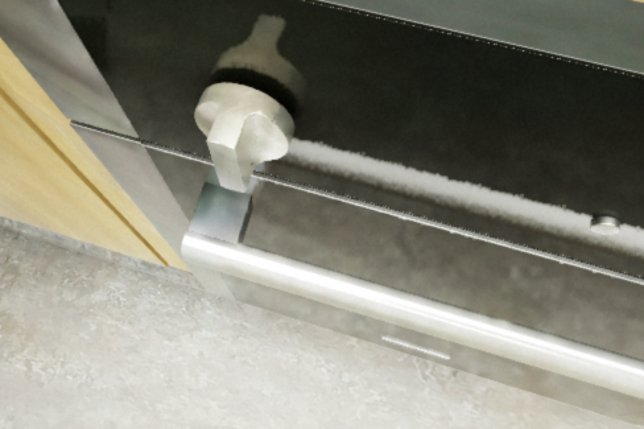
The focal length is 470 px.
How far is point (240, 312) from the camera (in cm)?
82.7
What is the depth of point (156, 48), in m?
0.175
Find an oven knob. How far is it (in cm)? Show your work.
Pixel: (243, 115)
Endpoints: (211, 154), (271, 97)
Span in the image = sqrt((271 - 211)**2 + (154 - 97)**2) = 83 px
Physical span ~ 3.0 cm
Depth = focal length * physical span / span in the image = 470 * 3.0 / 83 = 17.0 cm
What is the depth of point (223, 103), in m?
0.169
